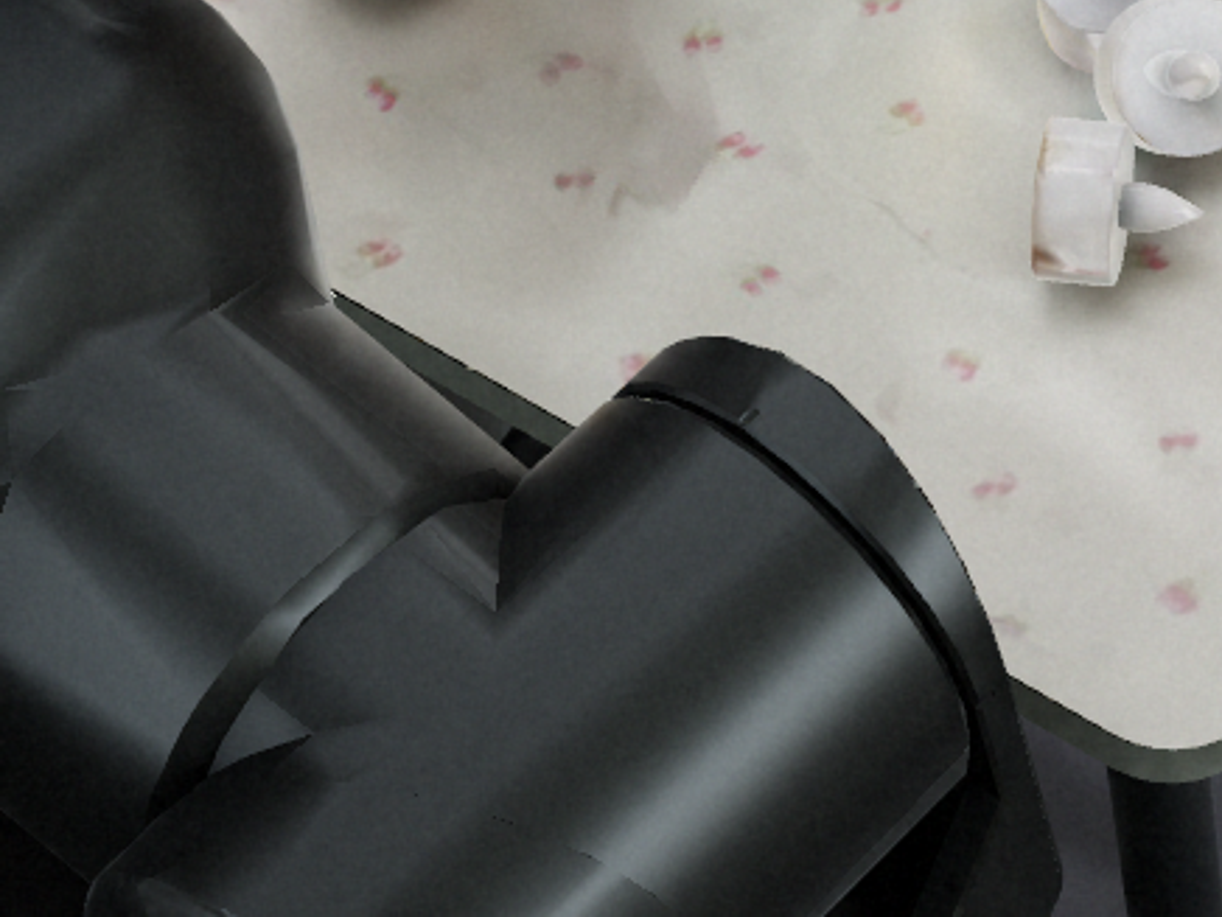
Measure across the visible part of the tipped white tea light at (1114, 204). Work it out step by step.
True span: about 4.1 cm
Edge pixels: (1031, 196), (1205, 213)
Span in the image = sqrt((1205 - 1031)^2 + (213 - 196)^2) = 175 px
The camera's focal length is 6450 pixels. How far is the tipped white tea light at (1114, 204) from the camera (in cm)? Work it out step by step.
Distance = focal length * true span / span in the image = 6450 * 4.1 / 175 = 151.1 cm
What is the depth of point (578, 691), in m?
1.020
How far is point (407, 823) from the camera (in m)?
1.007
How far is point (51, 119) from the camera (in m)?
1.058
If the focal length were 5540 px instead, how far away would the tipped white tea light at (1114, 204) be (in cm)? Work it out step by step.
Distance = focal length * true span / span in the image = 5540 * 4.1 / 175 = 129.8 cm
